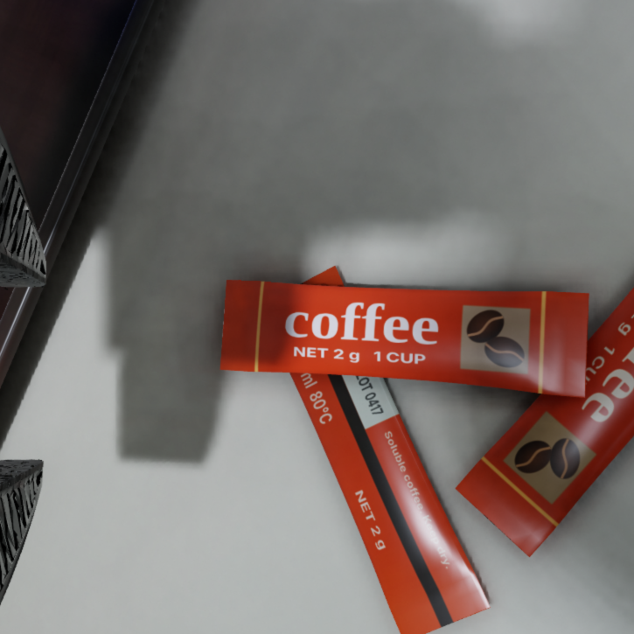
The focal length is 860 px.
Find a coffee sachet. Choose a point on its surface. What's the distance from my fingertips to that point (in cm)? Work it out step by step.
Where the fingertips would meet: at (27, 372), depth ≈ 19.5 cm
Coffee sachet: at (285, 330), depth ≈ 23.1 cm
Forward = object depth - fingertip depth = 23.1 - 19.5 = 3.6 cm
Right of the fingertips ≈ 5.5 cm
Down from the fingertips ≈ -0.9 cm
Total distance = √(forward² + right² + down²) = √(3.6² + 5.5² + (-0.9)²) = 6.6 cm
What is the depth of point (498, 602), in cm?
22.1
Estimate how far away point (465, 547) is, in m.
0.224
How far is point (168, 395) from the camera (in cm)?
25.1
